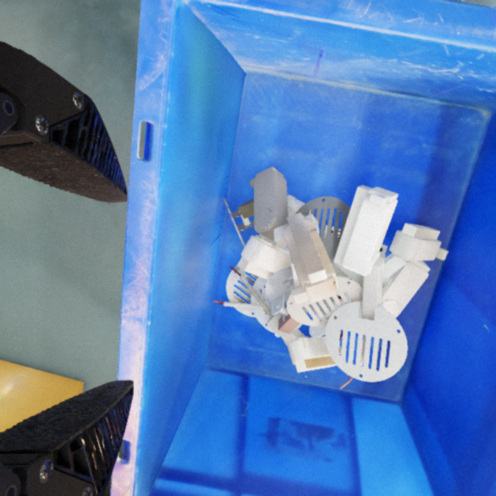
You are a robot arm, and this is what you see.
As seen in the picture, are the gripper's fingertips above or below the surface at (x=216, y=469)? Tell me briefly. In the picture, the gripper's fingertips are above the surface at (x=216, y=469).
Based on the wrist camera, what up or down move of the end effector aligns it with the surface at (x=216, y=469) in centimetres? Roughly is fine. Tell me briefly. Just 17 centimetres down.
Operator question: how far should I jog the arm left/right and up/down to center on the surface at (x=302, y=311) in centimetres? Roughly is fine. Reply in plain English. 7 centimetres right and 2 centimetres down in the end effector's frame.
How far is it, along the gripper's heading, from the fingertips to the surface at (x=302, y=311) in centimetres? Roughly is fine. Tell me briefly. Something like 20 centimetres.
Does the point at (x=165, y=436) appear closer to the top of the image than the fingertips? No.
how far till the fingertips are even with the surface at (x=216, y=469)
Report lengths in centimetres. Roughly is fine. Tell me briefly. 19 centimetres in the pointing direction.
